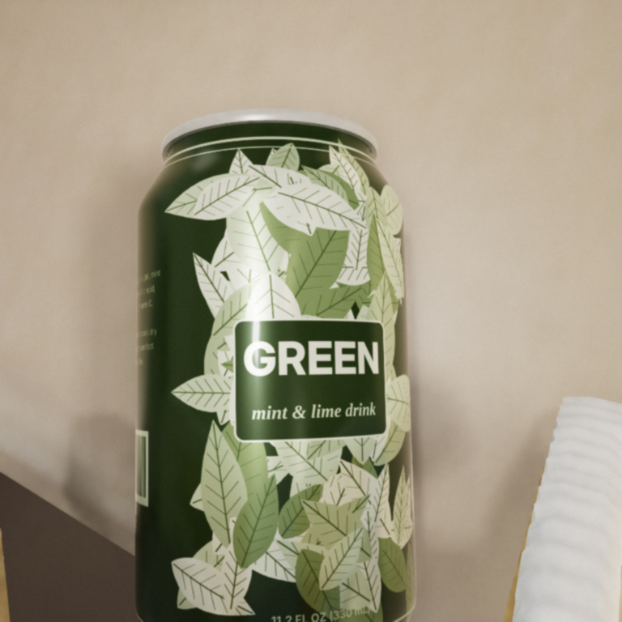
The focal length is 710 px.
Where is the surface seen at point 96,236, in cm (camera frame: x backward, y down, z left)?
(-22.2, -2.3, 6.7)

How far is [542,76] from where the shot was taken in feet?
0.679

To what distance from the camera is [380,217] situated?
0.519 feet

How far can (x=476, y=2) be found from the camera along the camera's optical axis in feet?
0.695

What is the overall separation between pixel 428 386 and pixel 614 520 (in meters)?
0.105

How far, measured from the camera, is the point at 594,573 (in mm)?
85

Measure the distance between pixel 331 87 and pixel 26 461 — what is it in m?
0.147

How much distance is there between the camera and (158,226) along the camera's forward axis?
156 millimetres

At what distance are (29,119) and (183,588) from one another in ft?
0.521

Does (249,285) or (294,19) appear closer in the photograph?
(249,285)

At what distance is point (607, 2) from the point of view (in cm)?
20.6

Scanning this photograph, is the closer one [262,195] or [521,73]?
[262,195]

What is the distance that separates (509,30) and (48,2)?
0.147 meters

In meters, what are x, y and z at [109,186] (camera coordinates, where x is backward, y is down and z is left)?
(-0.223, -0.039, 0.063)

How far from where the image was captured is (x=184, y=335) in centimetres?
14.9

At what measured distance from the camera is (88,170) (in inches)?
8.83

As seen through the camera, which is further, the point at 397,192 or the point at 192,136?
the point at 397,192
